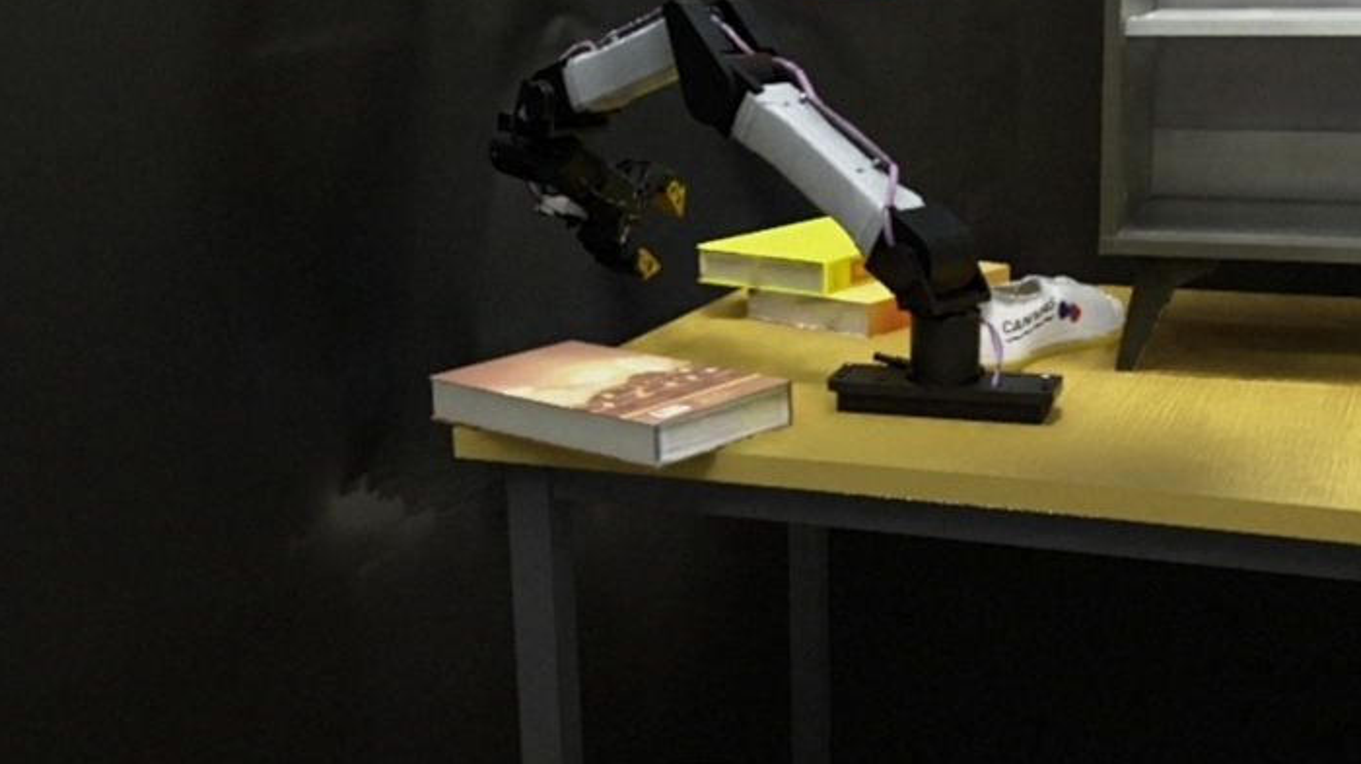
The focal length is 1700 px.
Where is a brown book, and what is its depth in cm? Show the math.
Position in the image: (605, 403)
Opposite edges: (439, 374), (769, 433)
Apparent size = sqrt((769 - 439)**2 + (433 - 374)**2) = 335 px
Actual size ~ 29.6 cm
Depth = focal length * actual size / apparent size = 1700 * 29.6 / 335 = 150.2 cm
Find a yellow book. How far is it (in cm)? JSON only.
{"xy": [811, 257], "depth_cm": 180.8}
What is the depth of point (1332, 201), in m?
1.781
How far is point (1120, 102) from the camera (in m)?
1.559
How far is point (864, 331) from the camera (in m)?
1.773
